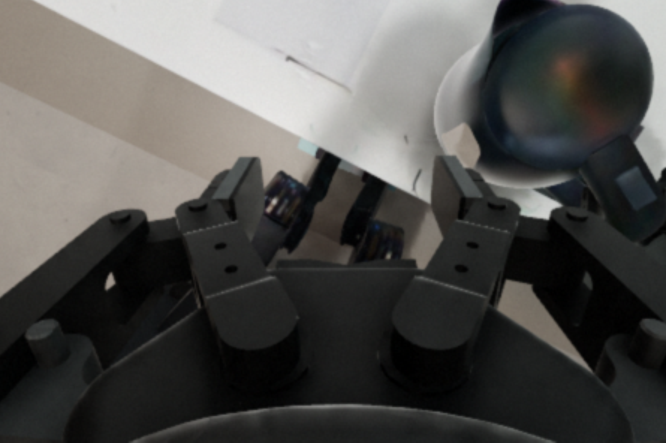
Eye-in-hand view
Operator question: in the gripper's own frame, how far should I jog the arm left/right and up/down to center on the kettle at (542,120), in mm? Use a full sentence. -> The alignment correction needed for the kettle at (542,120) in the end effector's frame is 136 millimeters right and 17 millimeters down.
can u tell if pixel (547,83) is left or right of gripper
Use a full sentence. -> To reach pixel (547,83), the hand has to go right.
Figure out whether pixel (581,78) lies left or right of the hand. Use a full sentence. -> Relative to the end effector, pixel (581,78) falls on the right.
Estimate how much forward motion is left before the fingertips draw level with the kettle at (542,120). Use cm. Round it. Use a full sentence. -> The approach depth from the fingertips to the kettle at (542,120) is about 14 centimeters.
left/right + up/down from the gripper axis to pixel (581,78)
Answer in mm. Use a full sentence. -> Aligning the claw with pixel (581,78) in the tool frame takes 158 millimeters right and 10 millimeters up.
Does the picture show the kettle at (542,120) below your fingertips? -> No.
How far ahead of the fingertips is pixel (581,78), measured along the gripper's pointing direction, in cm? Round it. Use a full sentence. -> Pixel (581,78) lies ahead of the gripper tips, along the gripper axis, by 15 centimeters.
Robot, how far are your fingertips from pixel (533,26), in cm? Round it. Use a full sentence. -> Right now, pixel (533,26) is 22 centimeters from the gripper tips.
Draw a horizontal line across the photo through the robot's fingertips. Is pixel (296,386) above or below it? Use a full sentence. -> Pixel (296,386) appears below the robot's fingertips in the photo.
